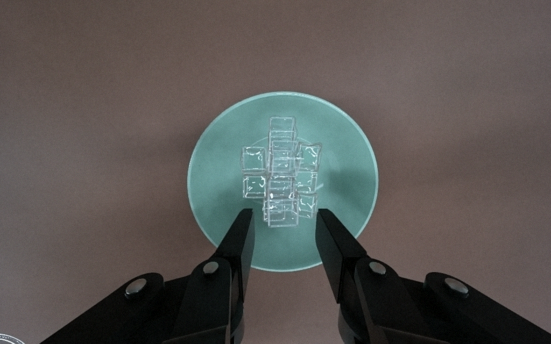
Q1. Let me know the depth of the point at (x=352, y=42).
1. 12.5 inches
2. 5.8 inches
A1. 2.

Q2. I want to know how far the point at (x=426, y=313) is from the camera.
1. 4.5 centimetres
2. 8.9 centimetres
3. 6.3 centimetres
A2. 1.

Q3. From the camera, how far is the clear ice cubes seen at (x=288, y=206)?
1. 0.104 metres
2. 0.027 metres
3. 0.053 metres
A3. 1.

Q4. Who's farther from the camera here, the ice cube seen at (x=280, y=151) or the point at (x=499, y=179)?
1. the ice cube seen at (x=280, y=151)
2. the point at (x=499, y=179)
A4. 2.

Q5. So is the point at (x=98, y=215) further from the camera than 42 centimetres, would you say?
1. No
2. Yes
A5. 1.

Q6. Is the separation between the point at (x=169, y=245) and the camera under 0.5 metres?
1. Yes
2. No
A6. 1.

